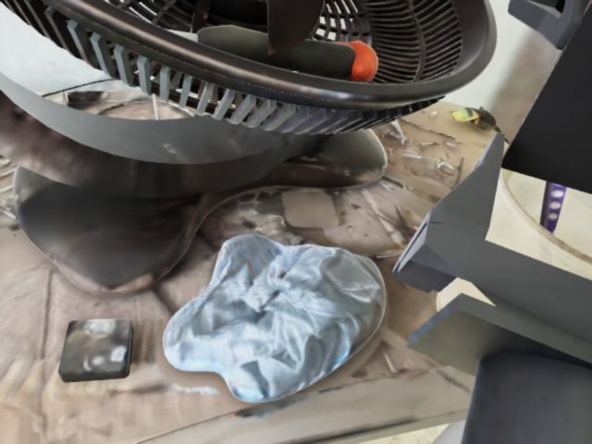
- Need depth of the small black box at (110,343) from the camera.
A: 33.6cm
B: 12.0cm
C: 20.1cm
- A
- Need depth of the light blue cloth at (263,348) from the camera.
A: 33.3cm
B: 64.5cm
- A
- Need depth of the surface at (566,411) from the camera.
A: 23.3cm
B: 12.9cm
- B
